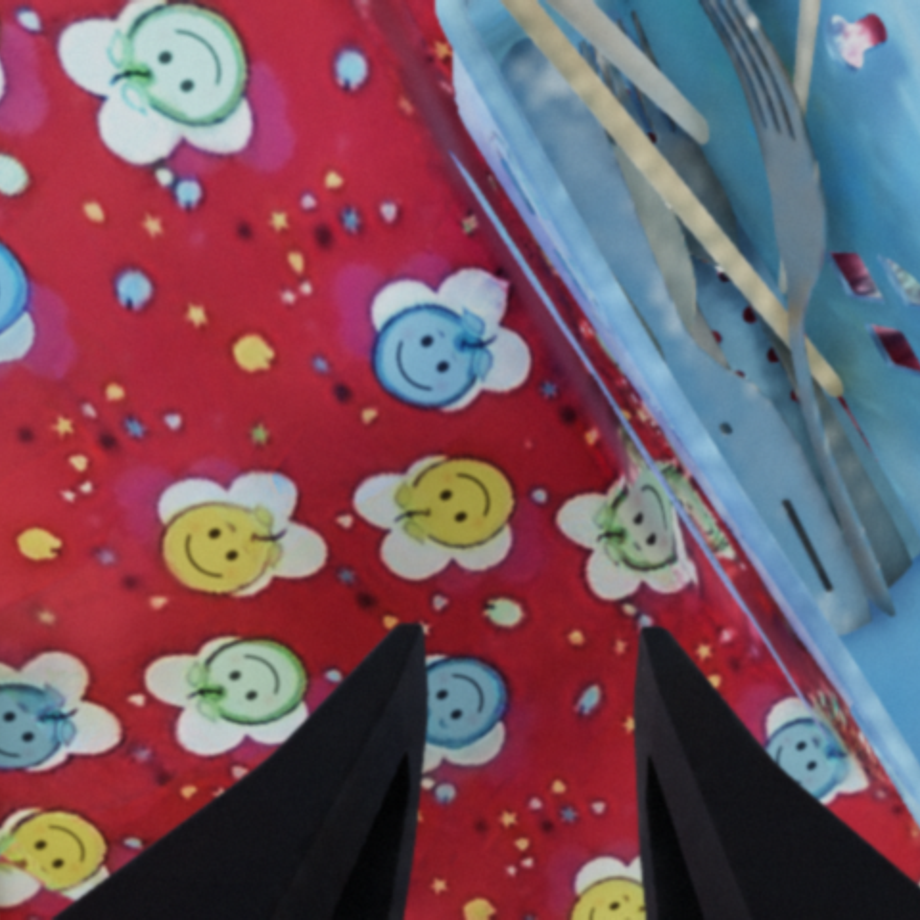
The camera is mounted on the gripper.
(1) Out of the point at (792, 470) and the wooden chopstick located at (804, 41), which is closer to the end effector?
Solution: the wooden chopstick located at (804, 41)
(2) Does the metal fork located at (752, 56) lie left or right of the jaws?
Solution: right
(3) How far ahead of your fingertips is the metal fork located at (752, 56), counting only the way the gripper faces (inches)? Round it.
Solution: 4 inches
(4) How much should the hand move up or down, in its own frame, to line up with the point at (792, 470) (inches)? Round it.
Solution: down 2 inches
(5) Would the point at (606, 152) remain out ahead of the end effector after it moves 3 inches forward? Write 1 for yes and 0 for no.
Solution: 1
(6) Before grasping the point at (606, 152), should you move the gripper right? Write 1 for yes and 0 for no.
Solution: 1
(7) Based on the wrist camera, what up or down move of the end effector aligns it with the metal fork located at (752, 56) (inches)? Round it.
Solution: up 2 inches
